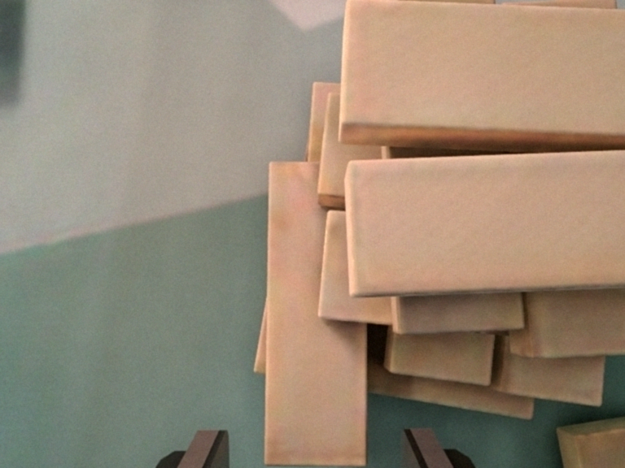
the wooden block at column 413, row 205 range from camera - 4.4 inches
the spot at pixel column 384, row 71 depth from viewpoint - 4.6 inches
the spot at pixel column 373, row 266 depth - 4.4 inches
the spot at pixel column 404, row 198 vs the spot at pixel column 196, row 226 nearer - the spot at pixel column 404, row 198
